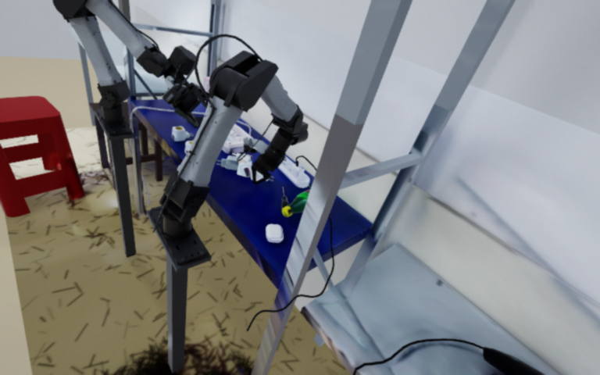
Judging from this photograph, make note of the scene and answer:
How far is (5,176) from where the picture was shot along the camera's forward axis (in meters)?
1.359

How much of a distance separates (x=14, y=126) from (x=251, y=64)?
134.5cm

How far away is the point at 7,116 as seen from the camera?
4.335 ft

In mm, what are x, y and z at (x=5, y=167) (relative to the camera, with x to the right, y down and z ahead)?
(-1368, -92, 1346)

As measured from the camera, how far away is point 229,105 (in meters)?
0.600

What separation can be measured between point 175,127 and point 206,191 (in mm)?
523

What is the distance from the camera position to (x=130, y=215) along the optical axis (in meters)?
1.299

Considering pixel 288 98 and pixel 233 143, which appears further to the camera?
pixel 233 143

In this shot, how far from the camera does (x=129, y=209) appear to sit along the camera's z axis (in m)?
1.281

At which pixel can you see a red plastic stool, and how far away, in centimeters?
(19, 116), 134.3 centimeters

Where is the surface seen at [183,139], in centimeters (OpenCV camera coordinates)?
(-43.8, -18.1, 109.4)

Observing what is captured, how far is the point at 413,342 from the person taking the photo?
0.635 metres

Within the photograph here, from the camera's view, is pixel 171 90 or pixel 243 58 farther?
pixel 171 90

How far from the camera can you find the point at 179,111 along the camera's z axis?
3.025 feet

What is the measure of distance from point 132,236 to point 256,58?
1.124 m

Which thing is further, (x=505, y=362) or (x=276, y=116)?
(x=276, y=116)

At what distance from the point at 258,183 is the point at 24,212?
4.528ft

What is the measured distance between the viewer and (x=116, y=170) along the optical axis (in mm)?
1147
